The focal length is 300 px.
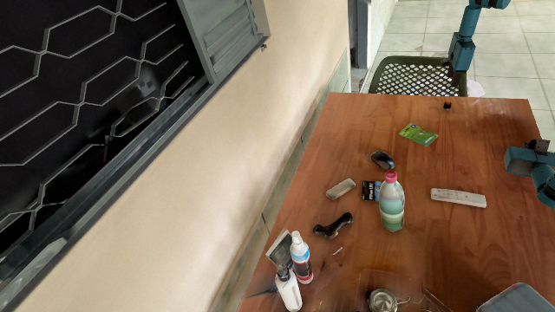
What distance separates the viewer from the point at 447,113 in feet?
3.958

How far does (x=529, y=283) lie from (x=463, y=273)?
0.451ft

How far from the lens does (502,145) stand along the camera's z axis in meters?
1.034

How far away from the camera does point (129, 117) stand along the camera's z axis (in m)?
0.722

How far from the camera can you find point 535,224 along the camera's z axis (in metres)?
0.812

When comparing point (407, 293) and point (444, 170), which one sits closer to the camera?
point (407, 293)

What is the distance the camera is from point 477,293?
71.5 centimetres

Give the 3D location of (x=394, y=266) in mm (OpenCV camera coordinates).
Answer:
(313, 297, 797)

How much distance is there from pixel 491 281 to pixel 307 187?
56.4 centimetres

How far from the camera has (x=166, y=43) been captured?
784 millimetres

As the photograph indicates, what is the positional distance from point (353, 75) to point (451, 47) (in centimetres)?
176.3

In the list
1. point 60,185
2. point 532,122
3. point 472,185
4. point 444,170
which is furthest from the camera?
point 532,122

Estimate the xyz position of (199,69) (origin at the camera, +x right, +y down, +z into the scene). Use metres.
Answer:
(-0.243, -0.270, 0.931)

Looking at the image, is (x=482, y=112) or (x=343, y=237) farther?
(x=482, y=112)

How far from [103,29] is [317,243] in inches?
30.23

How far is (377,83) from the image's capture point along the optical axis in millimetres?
1540

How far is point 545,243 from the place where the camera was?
30.30 inches
